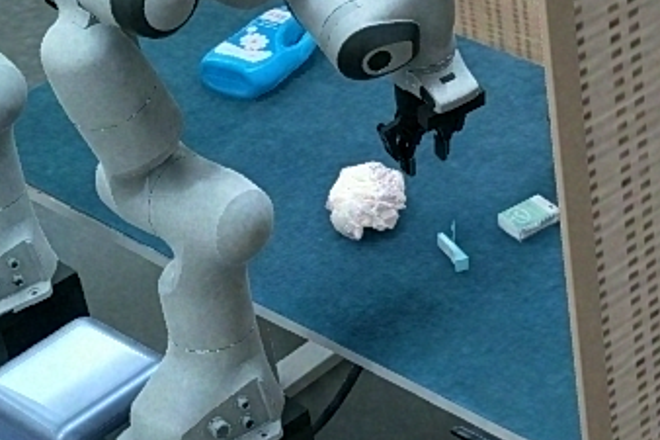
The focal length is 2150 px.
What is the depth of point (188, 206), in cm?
252.0
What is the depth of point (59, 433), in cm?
277.4
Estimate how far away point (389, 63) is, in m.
2.681
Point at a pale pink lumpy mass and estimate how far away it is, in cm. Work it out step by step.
Pixel: (358, 190)
Endpoints: (326, 209), (403, 191)
Size in the image = √((403 − 326)² + (209 − 191)²) = 79 px
True size ≈ 11.9 cm
Distance = focal length × true size / size in the image = 2150 × 11.9 / 79 = 323.9 cm
